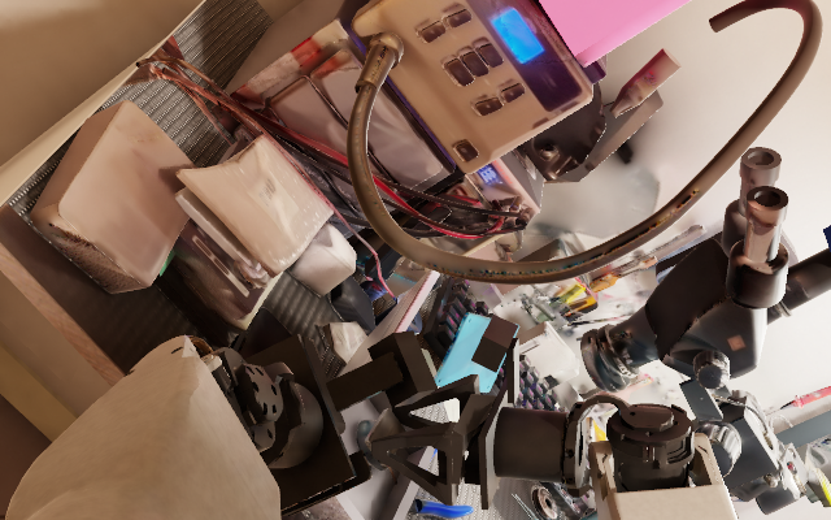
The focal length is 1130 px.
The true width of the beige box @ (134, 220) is 10.8 centimeters.
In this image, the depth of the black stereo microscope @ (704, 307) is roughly 112.2 centimeters.
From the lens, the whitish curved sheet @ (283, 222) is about 94.2 centimeters away.
